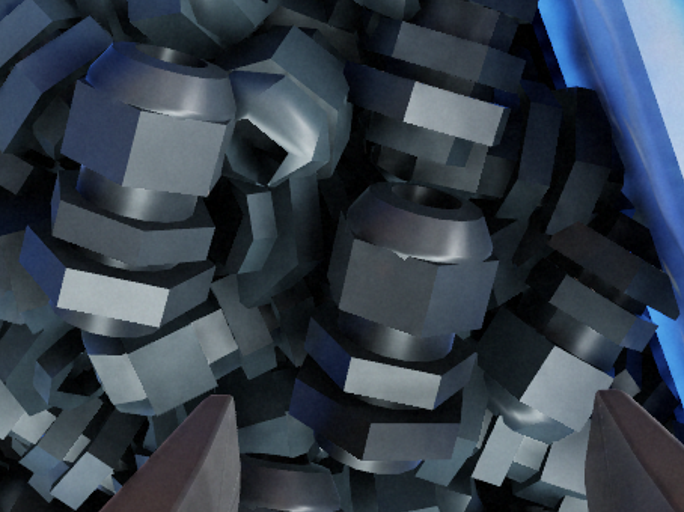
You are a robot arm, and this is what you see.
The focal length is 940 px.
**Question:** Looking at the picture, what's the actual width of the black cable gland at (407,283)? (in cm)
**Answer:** 2.0 cm

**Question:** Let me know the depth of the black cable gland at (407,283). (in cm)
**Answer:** 10.8 cm

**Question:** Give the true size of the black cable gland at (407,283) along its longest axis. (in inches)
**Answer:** 1.4 in

